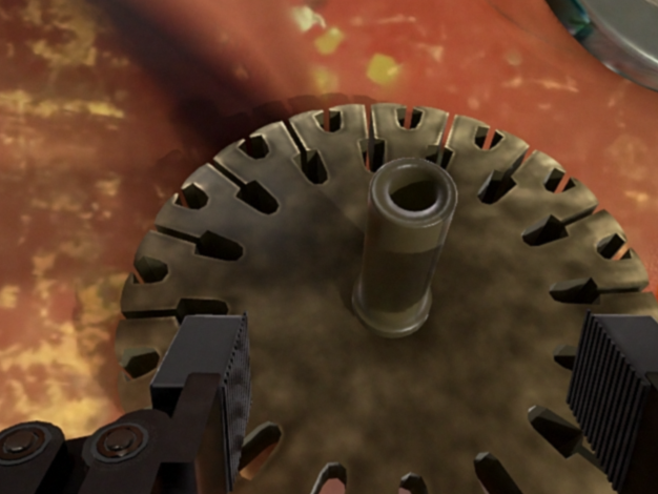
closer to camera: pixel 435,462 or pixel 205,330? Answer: Pixel 205,330 is nearer the lens.
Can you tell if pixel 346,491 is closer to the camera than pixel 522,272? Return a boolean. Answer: true
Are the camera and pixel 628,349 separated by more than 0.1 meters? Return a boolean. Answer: false
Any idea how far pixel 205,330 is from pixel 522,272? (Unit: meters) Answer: The distance is about 0.093 meters.
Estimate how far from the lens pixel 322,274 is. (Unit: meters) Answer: That's 0.145 meters.
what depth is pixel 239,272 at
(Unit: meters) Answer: Somewhere near 0.145 meters.
